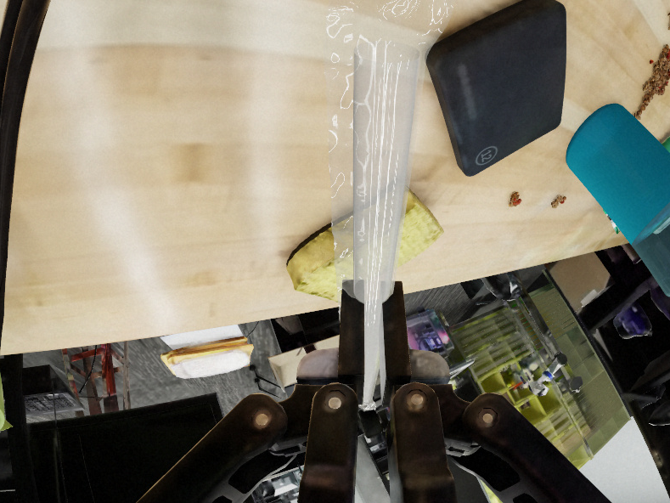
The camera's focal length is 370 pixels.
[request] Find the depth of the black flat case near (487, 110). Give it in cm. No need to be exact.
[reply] 20 cm
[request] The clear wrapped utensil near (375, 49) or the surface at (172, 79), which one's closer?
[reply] the clear wrapped utensil near (375, 49)
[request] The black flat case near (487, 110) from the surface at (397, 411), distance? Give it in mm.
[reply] 189 mm
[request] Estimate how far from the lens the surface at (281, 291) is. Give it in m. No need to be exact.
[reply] 0.32 m
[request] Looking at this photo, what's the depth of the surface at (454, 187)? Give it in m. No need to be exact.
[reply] 0.29 m
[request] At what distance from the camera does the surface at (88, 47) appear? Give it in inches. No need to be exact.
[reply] 4 in
